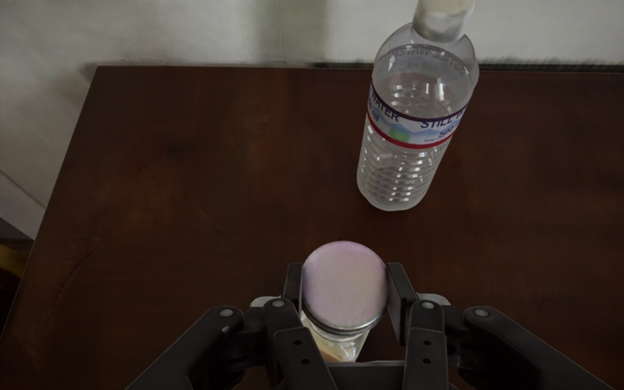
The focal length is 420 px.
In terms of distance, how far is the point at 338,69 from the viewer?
467 millimetres

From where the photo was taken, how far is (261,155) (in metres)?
0.412

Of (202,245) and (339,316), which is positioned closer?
(339,316)

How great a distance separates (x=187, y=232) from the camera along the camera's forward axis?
373 mm

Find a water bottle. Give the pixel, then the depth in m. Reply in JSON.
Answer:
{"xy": [414, 82], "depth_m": 0.244}

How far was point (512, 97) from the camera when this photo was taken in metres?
0.446

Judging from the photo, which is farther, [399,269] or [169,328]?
[169,328]

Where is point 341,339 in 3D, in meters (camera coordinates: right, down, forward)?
(0.016, 0.078, 0.230)

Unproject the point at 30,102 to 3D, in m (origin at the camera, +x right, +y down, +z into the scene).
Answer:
(-0.361, -0.118, 0.544)

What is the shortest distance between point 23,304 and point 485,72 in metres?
0.492

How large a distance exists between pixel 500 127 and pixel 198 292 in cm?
32.8

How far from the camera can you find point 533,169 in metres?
0.402

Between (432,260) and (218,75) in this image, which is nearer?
(432,260)

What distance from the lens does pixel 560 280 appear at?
1.147ft

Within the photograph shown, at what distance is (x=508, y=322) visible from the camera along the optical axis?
14.7 centimetres

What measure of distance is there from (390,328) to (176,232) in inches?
7.79

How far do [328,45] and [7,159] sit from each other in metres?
0.544

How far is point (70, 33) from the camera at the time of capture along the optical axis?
44.8cm
